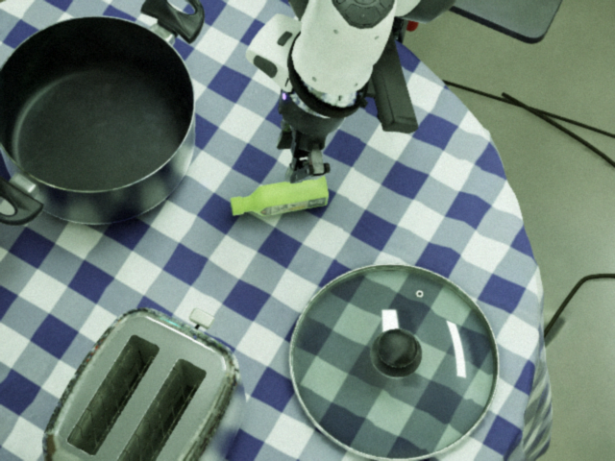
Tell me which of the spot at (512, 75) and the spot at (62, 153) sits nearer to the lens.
the spot at (62, 153)
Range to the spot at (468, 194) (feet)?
6.3 feet
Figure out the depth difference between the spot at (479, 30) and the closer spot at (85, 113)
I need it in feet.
3.2 feet
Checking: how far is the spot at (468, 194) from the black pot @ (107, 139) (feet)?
1.5 feet
